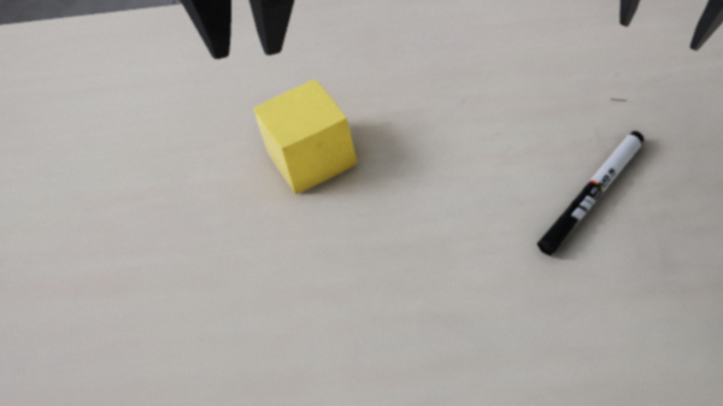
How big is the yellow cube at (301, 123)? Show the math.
True size ≈ 8.3 cm
Edges: (285, 91), (328, 178)
Size in the image = sqrt((328 - 285)^2 + (178 - 91)^2) = 97 px
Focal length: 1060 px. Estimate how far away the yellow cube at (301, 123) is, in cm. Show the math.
Depth = focal length * true size / size in the image = 1060 * 8.3 / 97 = 90.7 cm
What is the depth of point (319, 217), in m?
0.884
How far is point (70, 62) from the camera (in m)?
1.060
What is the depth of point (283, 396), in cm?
76.4
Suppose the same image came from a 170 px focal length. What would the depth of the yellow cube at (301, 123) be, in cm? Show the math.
Depth = focal length * true size / size in the image = 170 * 8.3 / 97 = 14.5 cm
